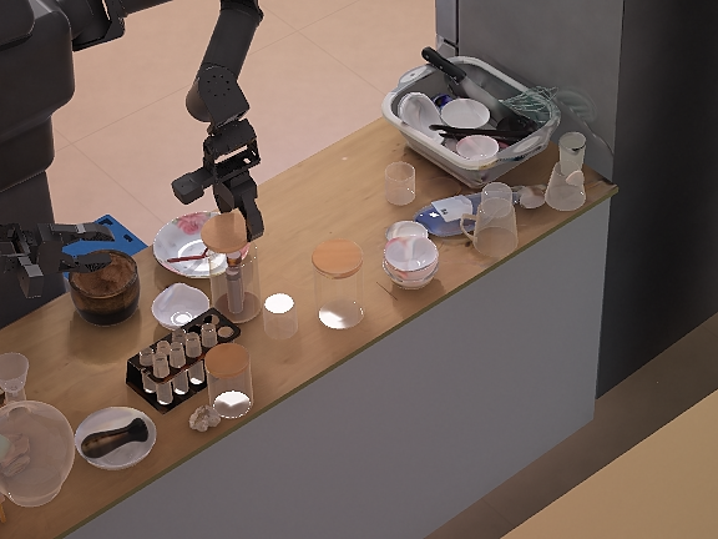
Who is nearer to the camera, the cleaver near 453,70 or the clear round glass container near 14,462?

It looks like the clear round glass container is nearer.

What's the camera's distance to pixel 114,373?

Roughly 4.03 m from the viewpoint.

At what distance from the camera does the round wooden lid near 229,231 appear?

The depth is 4.00 m.

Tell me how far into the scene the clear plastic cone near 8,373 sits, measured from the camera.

About 3.64 m.

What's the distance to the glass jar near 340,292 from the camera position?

Maybe 4.03 m.

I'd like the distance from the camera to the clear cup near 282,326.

The clear cup near 282,326 sits about 4.06 m away.

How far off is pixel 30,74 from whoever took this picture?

3.87 m from the camera.

